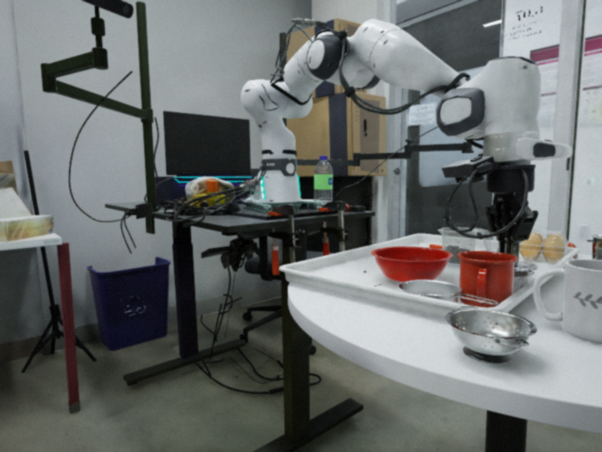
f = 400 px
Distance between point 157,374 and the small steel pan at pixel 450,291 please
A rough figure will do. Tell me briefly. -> About 1.6 meters.
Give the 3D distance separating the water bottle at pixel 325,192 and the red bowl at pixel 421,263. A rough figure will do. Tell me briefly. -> approx 0.7 meters
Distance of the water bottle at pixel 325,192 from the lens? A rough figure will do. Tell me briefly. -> Maybe 1.4 meters.
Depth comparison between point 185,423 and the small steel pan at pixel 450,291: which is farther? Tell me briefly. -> Point 185,423 is the more distant one.
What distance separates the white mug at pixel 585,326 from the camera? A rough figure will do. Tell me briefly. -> Roughly 0.5 meters.
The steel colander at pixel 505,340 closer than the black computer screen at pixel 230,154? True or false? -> true
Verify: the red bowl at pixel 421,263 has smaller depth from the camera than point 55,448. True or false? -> true
